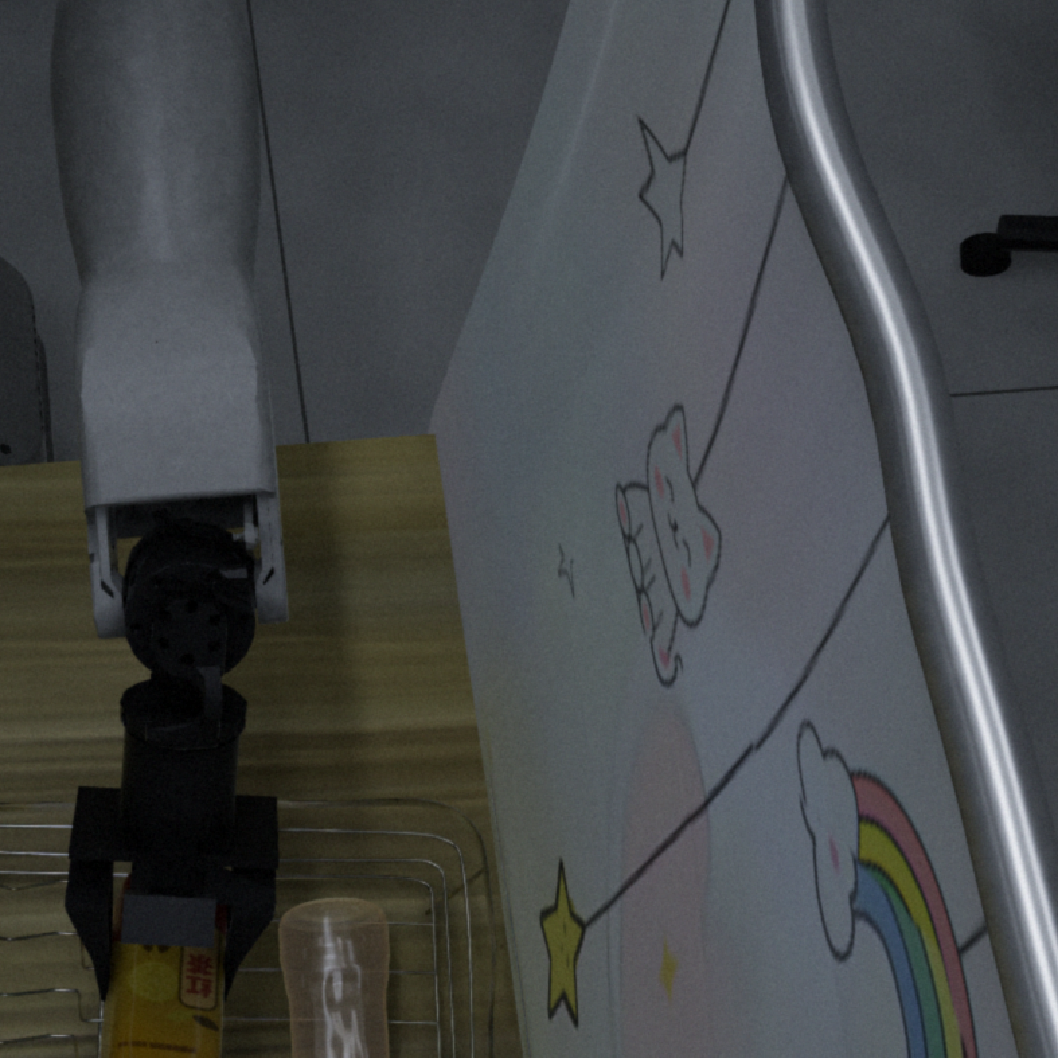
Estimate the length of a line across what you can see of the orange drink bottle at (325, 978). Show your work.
True size ~ 5.8 cm
Opposite edges: (283, 978), (388, 978)
Apparent size = 388 - 283 = 105 px
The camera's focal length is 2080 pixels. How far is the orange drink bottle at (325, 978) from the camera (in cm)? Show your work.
Depth = focal length * true size / apparent size = 2080 * 5.8 / 105 = 114.9 cm
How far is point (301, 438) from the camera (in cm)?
220.1
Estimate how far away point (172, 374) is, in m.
0.984
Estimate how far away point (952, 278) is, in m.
2.376
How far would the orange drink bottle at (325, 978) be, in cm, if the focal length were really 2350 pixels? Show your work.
Depth = focal length * true size / apparent size = 2350 * 5.8 / 105 = 129.8 cm
